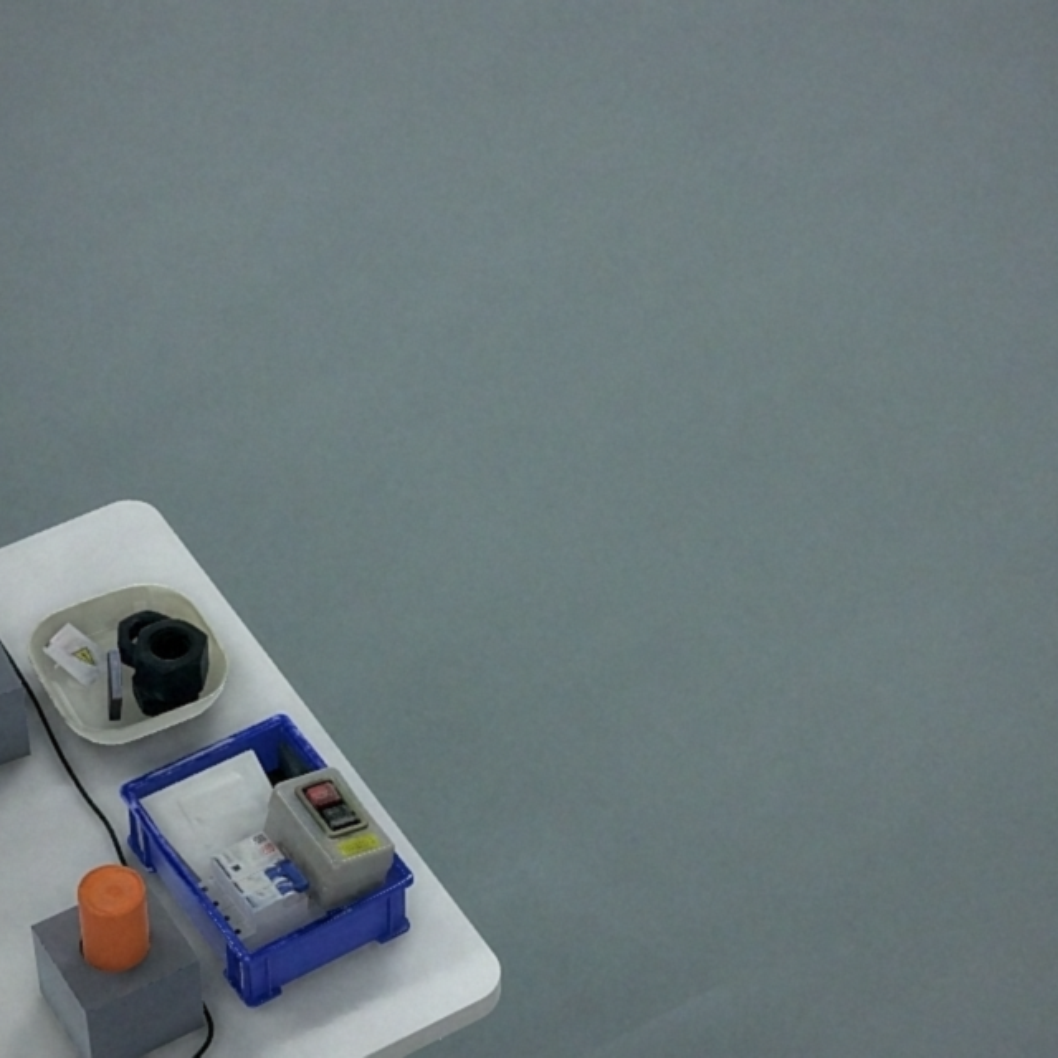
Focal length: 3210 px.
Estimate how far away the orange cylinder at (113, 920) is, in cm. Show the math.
Real size ≈ 7.7 cm
Edge pixels: (108, 864), (119, 970)
Size in pixels = √((119 − 108)² + (970 − 864)²) = 107 px
Distance = focal length × real size ÷ size in pixels = 3210 × 7.7 ÷ 107 = 231.0 cm
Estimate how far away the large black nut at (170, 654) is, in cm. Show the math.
Real size ≈ 6.5 cm
Edge pixels: (169, 620), (173, 700)
Size in pixels = √((173 − 169)² + (700 − 620)²) = 80 px
Distance = focal length × real size ÷ size in pixels = 3210 × 6.5 ÷ 80 = 260.8 cm
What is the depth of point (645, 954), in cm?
333.2
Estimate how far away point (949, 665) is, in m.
3.632
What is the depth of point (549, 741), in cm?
353.2
